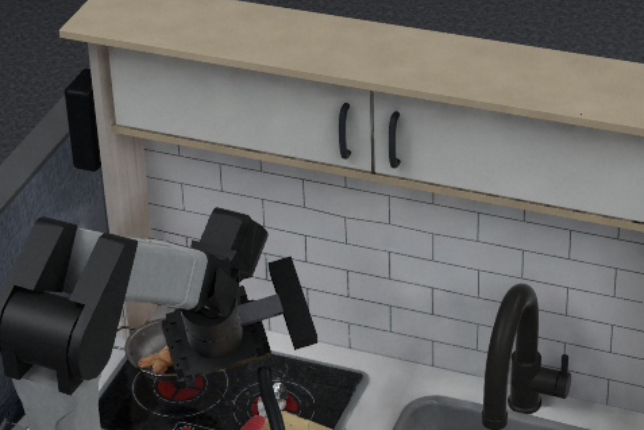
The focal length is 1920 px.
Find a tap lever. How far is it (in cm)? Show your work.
Position in the image: (560, 384)
Edges: (561, 398), (568, 355)
Size in the image = sqrt((568 - 561)**2 + (398 - 355)**2) = 44 px
Physical size ~ 4.9 cm
Depth = focal length * physical size / size in the image = 1920 * 4.9 / 44 = 213.8 cm
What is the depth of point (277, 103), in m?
1.976
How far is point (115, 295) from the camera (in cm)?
162.0
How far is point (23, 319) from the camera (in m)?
1.605
